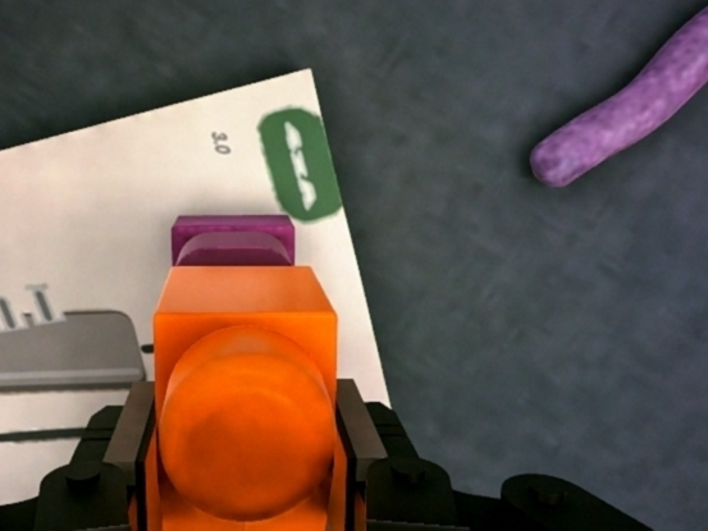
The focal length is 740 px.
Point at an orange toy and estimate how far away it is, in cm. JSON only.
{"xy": [246, 362], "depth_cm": 10.8}
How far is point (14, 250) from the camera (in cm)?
20.5
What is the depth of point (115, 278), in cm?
20.8
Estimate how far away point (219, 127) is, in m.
0.200
